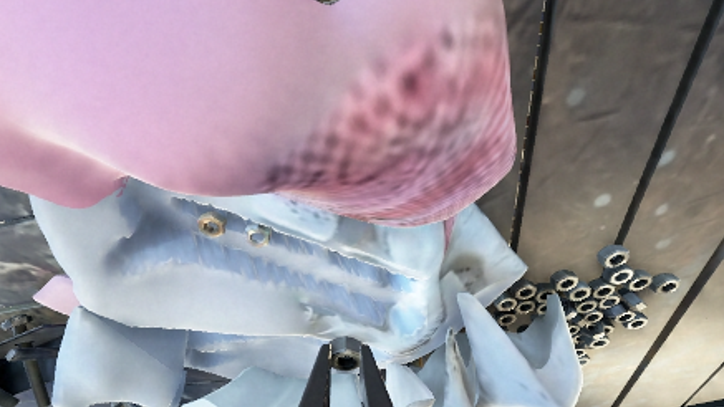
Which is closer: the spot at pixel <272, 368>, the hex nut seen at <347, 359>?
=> hex nut seen at <347, 359>
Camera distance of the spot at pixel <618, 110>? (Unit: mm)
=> 135
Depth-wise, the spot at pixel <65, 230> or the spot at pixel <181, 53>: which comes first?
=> spot at pixel <181, 53>
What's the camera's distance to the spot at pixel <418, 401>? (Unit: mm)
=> 161
